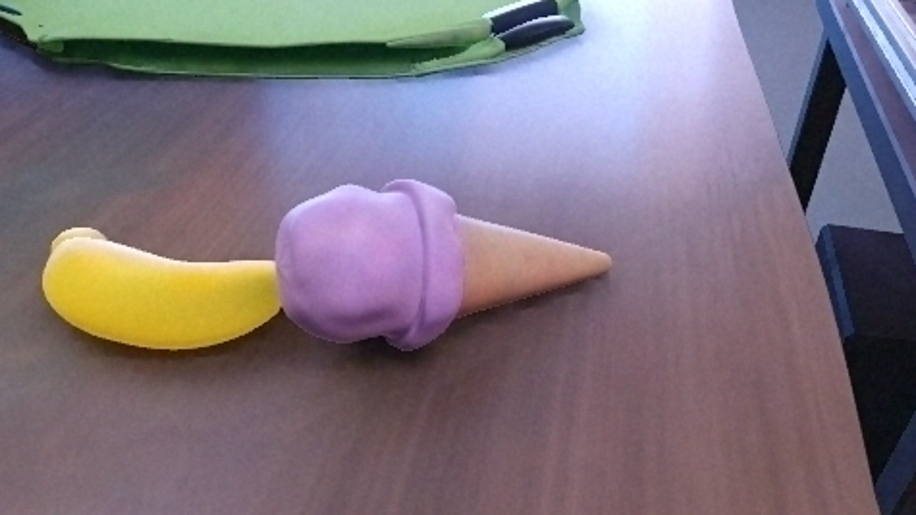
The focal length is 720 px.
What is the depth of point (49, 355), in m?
0.174
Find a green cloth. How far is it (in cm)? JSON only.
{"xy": [78, 4], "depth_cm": 30.9}
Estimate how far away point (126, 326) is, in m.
0.165
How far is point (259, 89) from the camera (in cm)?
29.6
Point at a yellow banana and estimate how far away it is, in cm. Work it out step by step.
Location: (91, 294)
Edges: (42, 274), (273, 316)
Apparent size = sqrt((273 - 42)**2 + (316 - 274)**2) = 235 px
Physical size ~ 5.4 cm
Depth = focal length * physical size / apparent size = 720 * 5.4 / 235 = 16.5 cm
